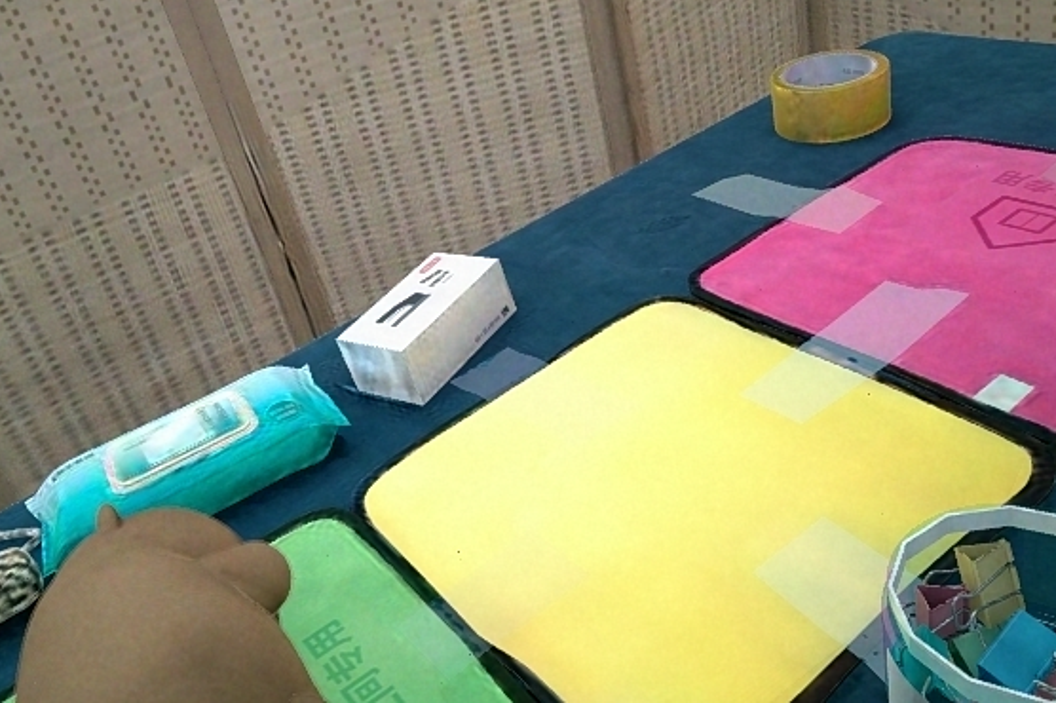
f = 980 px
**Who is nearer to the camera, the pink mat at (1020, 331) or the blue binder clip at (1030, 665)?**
blue binder clip

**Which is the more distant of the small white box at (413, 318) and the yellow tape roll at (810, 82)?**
yellow tape roll

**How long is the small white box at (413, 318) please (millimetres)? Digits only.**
145

